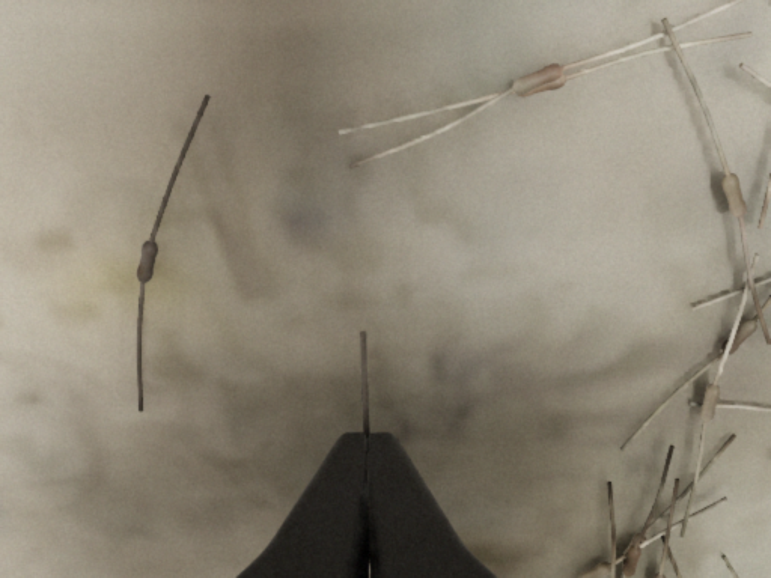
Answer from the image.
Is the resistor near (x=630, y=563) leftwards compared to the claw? No
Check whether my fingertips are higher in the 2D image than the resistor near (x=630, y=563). Yes
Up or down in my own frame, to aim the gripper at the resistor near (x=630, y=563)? down
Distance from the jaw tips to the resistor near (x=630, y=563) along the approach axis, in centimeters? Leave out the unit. 3
